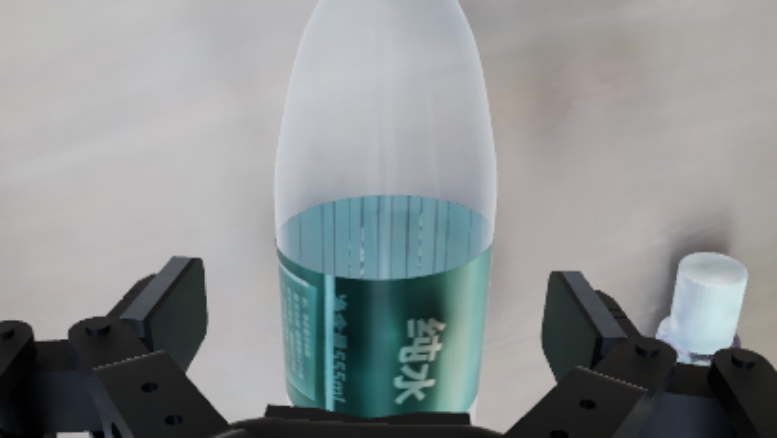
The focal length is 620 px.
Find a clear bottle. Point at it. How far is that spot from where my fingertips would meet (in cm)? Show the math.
Where the fingertips would meet: at (375, 292), depth ≈ 15.5 cm
Clear bottle: at (421, 209), depth ≈ 14.7 cm
Ahead = object depth - fingertip depth = 14.7 - 15.5 = -0.8 cm
Right of the fingertips ≈ 1.1 cm
Down from the fingertips ≈ -2.1 cm
Distance = √(ahead² + right² + down²) = √((-0.8)² + 1.1² + (-2.1)²) = 2.5 cm
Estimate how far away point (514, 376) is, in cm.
23.6
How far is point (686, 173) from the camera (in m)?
0.210
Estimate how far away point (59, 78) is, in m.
0.200
